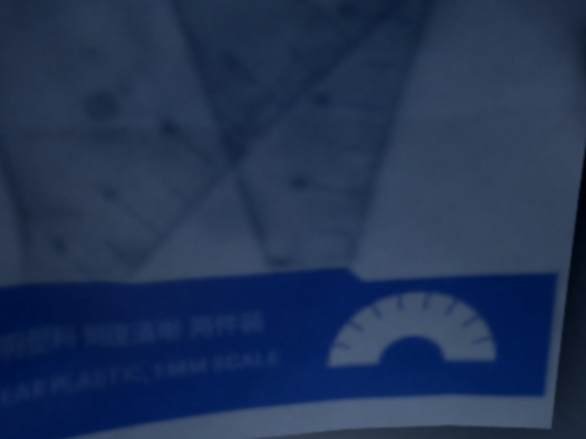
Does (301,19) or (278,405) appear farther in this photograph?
(278,405)

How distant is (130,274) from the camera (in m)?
0.111

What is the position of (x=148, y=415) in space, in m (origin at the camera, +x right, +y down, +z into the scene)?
(-0.017, 0.024, 0.119)

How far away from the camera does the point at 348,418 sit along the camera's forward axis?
12.4cm

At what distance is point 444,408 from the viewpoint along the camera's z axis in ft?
0.406

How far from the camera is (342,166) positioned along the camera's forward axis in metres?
0.108

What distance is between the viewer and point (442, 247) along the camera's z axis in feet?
0.372

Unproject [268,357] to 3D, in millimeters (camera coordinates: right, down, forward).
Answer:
(-3, 17, 118)

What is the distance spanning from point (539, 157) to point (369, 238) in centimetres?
2.1

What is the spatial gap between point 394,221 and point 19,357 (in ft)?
0.149

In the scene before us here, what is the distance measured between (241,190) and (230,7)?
2.1 centimetres

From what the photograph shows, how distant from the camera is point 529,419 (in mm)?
124

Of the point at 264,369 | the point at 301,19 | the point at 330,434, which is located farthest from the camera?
the point at 330,434

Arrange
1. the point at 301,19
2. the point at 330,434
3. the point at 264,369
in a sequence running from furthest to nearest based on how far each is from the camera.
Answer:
the point at 330,434 → the point at 264,369 → the point at 301,19

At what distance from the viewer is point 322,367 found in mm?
120

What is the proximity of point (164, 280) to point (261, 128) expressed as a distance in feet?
0.069

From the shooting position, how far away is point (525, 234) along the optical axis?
11.3 cm

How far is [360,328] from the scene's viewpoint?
0.118m

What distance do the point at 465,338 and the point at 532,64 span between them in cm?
3.5

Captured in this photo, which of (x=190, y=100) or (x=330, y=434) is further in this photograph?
(x=330, y=434)

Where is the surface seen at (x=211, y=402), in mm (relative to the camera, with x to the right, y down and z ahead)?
(-10, 22, 120)

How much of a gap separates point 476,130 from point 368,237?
17 mm

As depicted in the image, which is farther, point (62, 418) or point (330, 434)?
point (330, 434)
